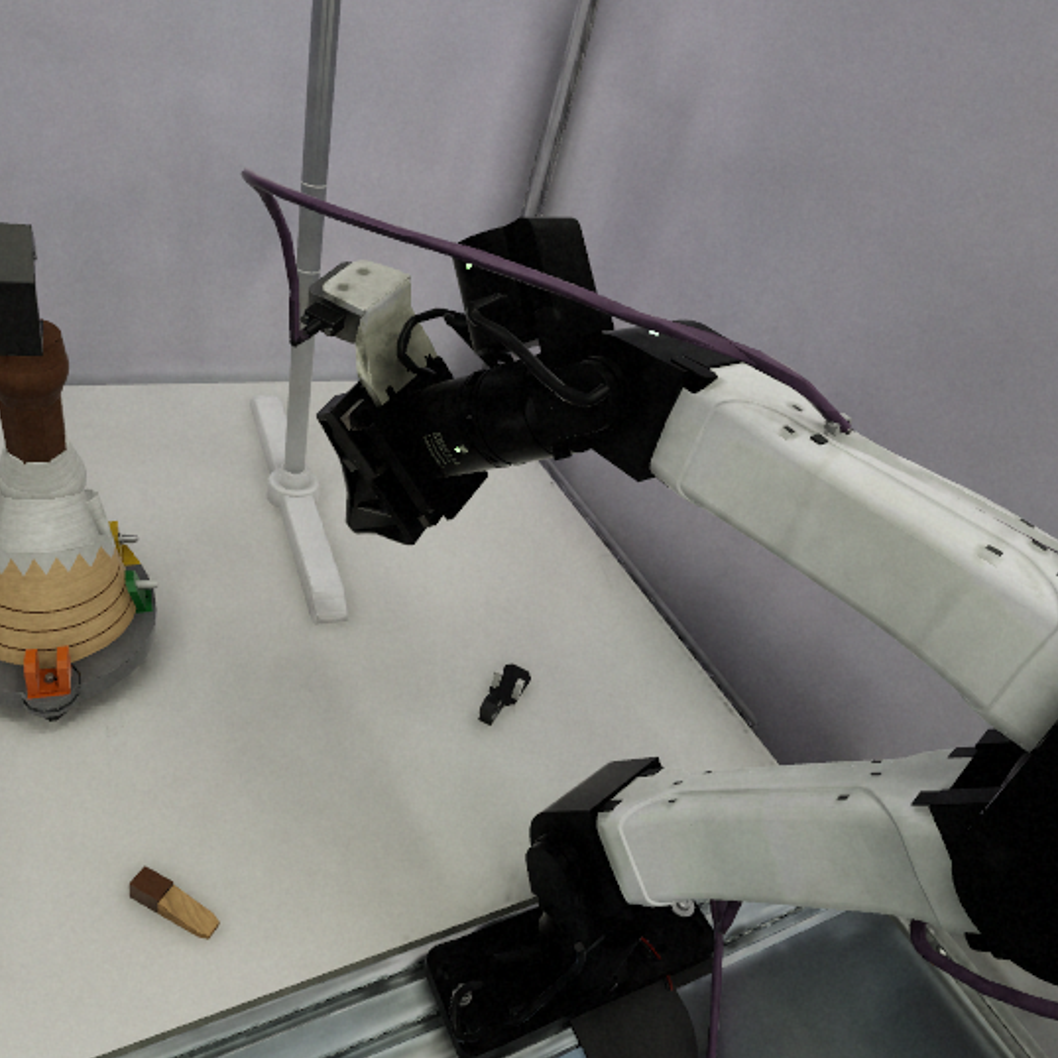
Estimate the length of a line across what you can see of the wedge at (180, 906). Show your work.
Real size ≈ 5.9 cm
Opposite edges: (133, 878), (215, 928)
Size in pixels = sqrt((215 - 133)^2 + (928 - 878)^2) = 96 px
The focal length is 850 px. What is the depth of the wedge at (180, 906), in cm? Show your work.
Depth = focal length * real size / size in pixels = 850 * 5.9 / 96 = 52.2 cm
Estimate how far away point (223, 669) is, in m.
0.690
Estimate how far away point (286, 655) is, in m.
0.717
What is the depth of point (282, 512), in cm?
85.9
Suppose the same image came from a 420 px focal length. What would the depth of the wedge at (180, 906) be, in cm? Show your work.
Depth = focal length * real size / size in pixels = 420 * 5.9 / 96 = 25.8 cm
